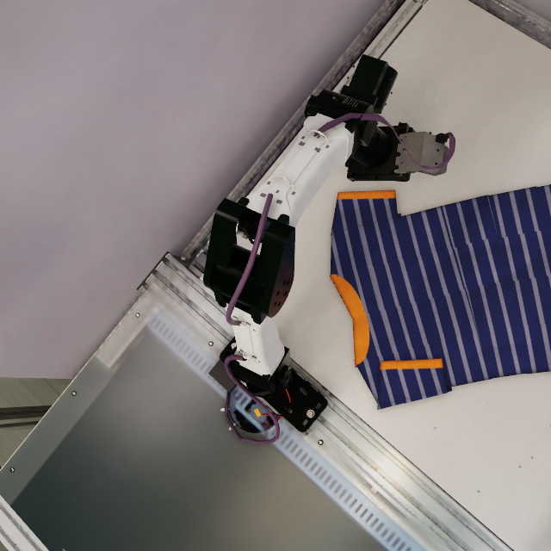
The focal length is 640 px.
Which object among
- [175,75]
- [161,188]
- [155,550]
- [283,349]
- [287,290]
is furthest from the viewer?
[155,550]

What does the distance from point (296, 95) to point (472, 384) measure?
2.000ft

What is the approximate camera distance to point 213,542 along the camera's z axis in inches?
42.97

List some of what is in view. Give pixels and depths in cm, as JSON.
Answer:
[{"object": "shirt", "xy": [422, 302], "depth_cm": 107.7}]

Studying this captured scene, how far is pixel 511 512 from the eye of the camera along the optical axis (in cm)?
99.8

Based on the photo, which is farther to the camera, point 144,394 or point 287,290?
point 144,394

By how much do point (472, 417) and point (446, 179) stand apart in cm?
40.3

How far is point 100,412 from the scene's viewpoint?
46.40 inches

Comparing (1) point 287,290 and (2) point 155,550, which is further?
(2) point 155,550

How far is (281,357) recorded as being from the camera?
954mm

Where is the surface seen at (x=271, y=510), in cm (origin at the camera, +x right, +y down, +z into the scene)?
(-0.7, 39.7, 107.8)

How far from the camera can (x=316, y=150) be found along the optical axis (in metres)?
0.769

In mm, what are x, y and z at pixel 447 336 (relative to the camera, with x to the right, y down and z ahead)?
(284, 100, 1059)

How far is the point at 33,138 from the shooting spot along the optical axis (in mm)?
749

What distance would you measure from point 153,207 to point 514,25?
713 mm

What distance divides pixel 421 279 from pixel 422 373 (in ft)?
0.516

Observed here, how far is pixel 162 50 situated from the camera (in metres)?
0.827

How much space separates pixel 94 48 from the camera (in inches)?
28.88
